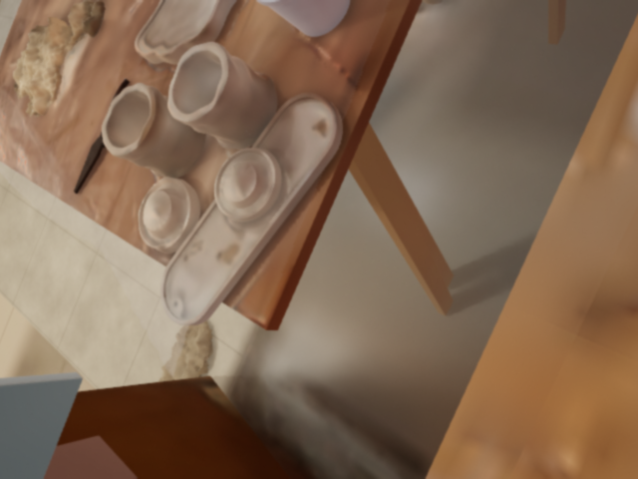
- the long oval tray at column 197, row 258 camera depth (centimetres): 47
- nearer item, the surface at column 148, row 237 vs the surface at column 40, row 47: surface at column 148, row 237
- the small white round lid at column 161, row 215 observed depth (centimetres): 48
